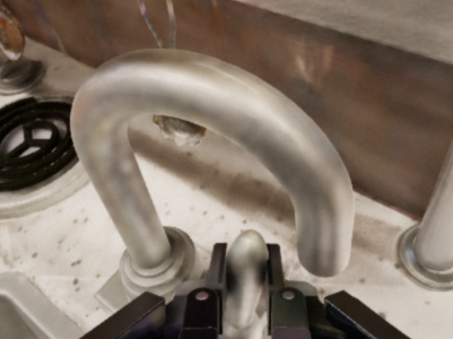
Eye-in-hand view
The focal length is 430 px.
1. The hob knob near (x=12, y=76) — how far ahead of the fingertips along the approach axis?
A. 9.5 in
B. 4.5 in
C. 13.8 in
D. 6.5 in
A
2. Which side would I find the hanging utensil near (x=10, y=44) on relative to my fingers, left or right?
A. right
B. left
B
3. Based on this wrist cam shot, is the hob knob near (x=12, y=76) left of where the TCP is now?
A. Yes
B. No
A
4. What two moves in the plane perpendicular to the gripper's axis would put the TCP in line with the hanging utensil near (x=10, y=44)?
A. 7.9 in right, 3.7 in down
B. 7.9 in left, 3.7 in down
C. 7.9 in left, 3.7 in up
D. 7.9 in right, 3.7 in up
C
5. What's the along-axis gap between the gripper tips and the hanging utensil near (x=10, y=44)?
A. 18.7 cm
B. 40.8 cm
A
